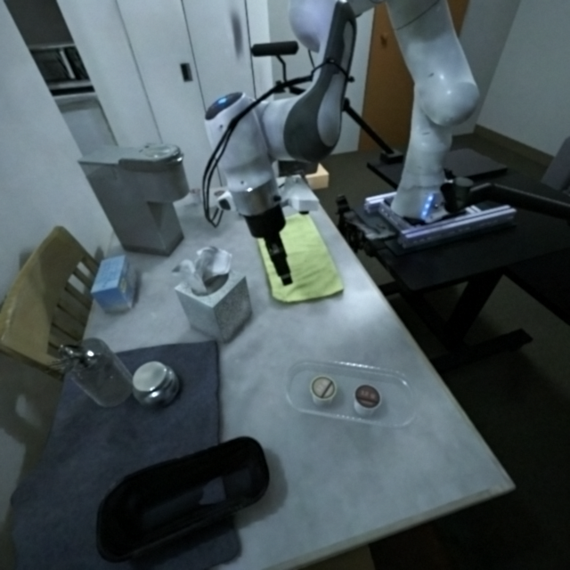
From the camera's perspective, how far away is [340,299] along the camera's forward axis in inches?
30.98

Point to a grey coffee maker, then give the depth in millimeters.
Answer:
(118, 189), 809 millimeters

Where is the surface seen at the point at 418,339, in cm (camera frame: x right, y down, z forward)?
(69.5, 28.6, 157.7)

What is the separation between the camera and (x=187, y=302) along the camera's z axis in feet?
2.183

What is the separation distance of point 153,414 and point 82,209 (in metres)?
0.966

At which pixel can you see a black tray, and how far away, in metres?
[125,532], 0.437 metres

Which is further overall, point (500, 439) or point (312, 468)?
point (500, 439)

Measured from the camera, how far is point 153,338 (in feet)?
2.379

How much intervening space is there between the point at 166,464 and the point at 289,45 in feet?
3.845

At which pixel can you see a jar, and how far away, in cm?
[160, 397], 57.1 cm

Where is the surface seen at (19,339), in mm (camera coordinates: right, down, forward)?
(-530, 109, 602)

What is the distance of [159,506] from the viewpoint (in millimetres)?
478

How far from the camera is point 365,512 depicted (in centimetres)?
46.8

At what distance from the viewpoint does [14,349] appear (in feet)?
1.921

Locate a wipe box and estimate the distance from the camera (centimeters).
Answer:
(212,309), 61.8 centimeters

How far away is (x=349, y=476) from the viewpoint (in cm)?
50.3

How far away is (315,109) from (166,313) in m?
0.590

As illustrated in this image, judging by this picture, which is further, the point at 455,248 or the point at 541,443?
the point at 541,443

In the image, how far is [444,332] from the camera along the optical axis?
4.663 feet

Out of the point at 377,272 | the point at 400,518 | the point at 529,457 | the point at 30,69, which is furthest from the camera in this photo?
the point at 377,272

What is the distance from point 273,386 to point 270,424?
0.077m
